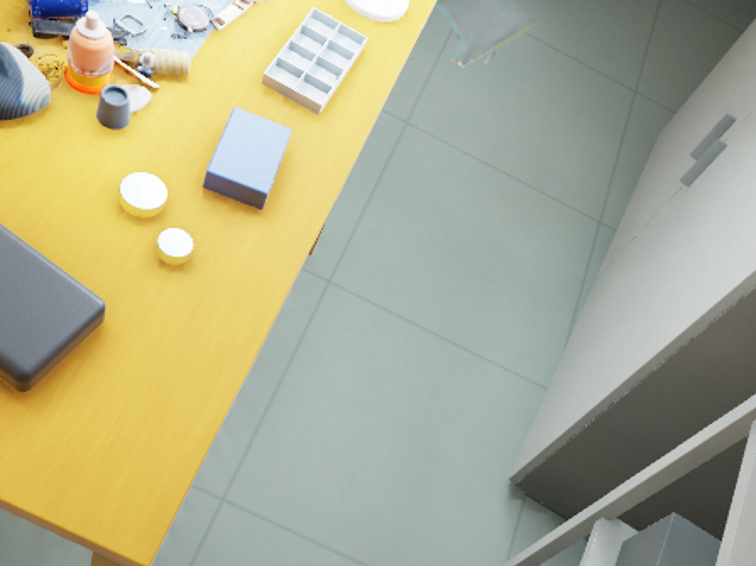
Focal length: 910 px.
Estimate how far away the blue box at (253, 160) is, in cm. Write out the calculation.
Physical size ≈ 7.9 cm
Edge pixels: (216, 146), (277, 169)
Size in the image = sqrt((277 - 216)^2 + (169 - 146)^2) = 65 px
Depth = focal length * physical size / size in the image = 910 * 7.9 / 65 = 110.6 cm
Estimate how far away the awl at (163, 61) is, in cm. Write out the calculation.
Physical size ≈ 7.9 cm
Edge pixels: (128, 61), (189, 61)
Size in the image = 189 - 128 = 61 px
Depth = focal length * physical size / size in the image = 910 * 7.9 / 61 = 117.9 cm
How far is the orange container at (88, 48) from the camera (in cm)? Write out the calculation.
Physical size ≈ 10.5 cm
Edge pixels: (88, 12), (88, 94)
Size in the image = 94 - 12 = 82 px
Depth = focal length * physical size / size in the image = 910 * 10.5 / 82 = 116.5 cm
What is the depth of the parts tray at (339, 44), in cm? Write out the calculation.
Physical size ≈ 9.3 cm
Edge pixels: (286, 42), (342, 79)
Size in the image = sqrt((342 - 286)^2 + (79 - 42)^2) = 67 px
Depth = focal length * physical size / size in the image = 910 * 9.3 / 67 = 126.3 cm
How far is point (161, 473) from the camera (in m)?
0.956
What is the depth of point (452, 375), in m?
2.244
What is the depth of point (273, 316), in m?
1.091
